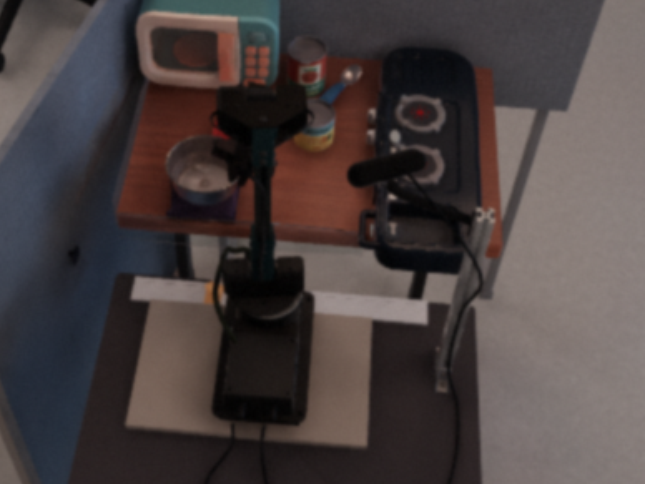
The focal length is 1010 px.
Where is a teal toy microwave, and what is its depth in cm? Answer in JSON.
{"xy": [193, 30], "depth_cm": 163.9}
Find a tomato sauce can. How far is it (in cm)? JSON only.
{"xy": [313, 50], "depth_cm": 168.3}
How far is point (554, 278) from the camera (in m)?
2.378
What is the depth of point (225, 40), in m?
1.626
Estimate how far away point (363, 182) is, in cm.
112.8
